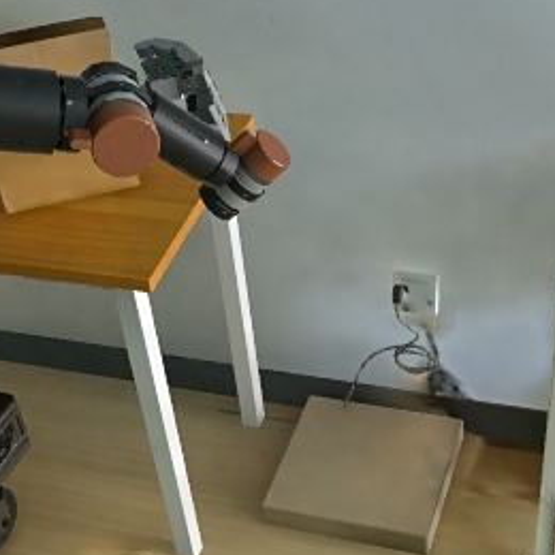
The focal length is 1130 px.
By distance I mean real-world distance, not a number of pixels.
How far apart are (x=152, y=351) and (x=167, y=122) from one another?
1.547ft

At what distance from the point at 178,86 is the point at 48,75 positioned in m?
0.37

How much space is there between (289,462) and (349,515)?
7.64 inches

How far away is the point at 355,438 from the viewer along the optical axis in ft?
7.76

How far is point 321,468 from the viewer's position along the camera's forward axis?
2.31 meters

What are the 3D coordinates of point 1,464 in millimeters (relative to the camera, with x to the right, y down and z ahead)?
(-524, 354, 2108)

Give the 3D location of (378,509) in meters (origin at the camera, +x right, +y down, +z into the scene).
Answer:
(0.201, 0.458, 2.205)

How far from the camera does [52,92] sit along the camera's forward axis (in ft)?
4.67

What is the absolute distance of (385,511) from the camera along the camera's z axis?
2.20 meters

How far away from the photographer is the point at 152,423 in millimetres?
1987

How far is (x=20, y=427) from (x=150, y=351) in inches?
17.08

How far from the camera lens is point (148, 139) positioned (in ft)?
4.76

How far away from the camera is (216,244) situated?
2.21m

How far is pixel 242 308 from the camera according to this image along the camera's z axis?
2298 mm
